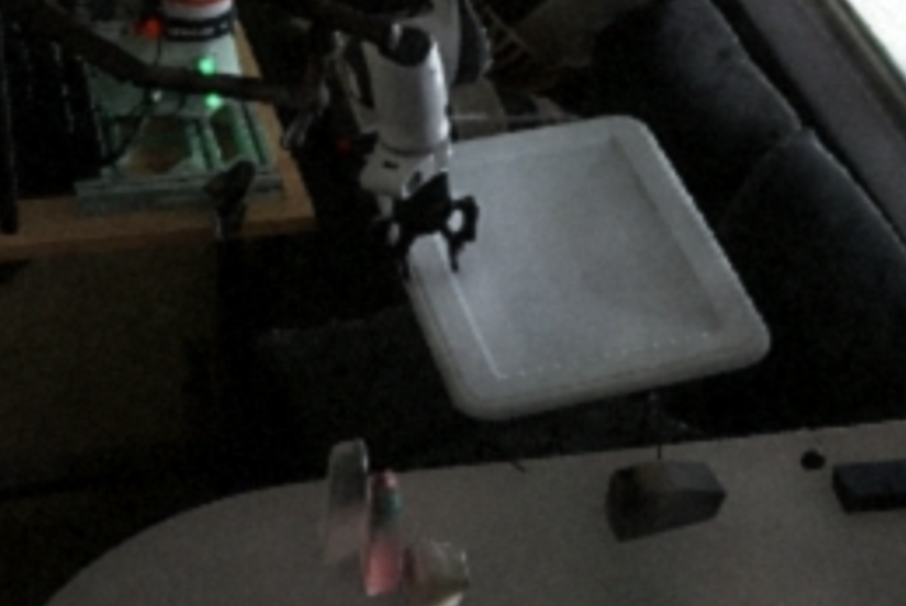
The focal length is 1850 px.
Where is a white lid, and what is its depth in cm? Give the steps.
Pixel: (557, 204)
Edges: (409, 297), (709, 230)
Span in pixels = √((709 - 409)² + (297 - 230)²) = 307 px
True span ≈ 41.7 cm
Depth = focal length · true span / span in pixels = 1850 · 41.7 / 307 = 251.3 cm
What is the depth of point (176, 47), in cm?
267.0
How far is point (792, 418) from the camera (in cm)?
252.1
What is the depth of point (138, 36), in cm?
268.4
